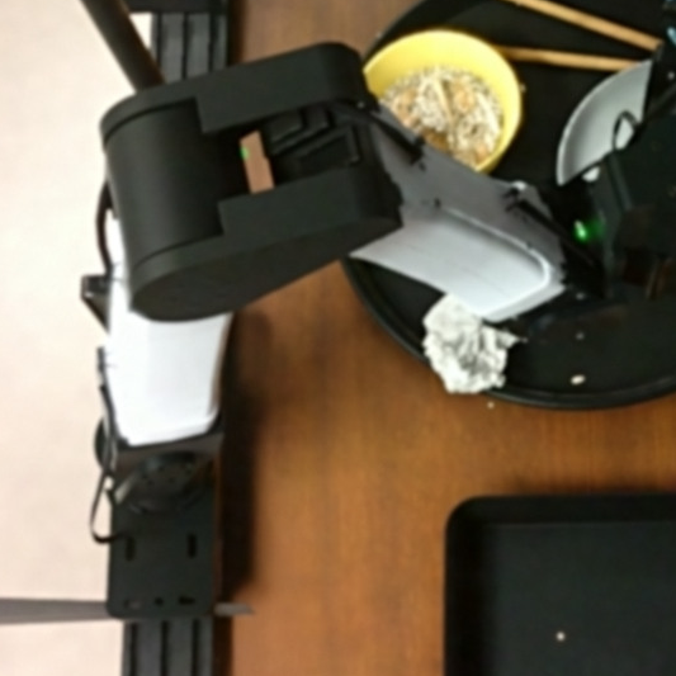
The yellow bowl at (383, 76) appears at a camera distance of one thousand one hundred fifty-one millimetres.
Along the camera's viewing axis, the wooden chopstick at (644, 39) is one thousand one hundred fifty-two millimetres out.
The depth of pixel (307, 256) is six hundred ninety-eight millimetres.
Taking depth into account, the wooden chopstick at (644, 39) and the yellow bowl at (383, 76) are one hundred ninety-six millimetres apart.
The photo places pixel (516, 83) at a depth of one thousand one hundred sixty-eight millimetres.
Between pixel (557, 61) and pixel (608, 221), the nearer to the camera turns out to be pixel (608, 221).
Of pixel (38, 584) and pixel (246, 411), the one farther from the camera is pixel (38, 584).
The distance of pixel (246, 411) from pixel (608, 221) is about three hundred sixty-five millimetres.
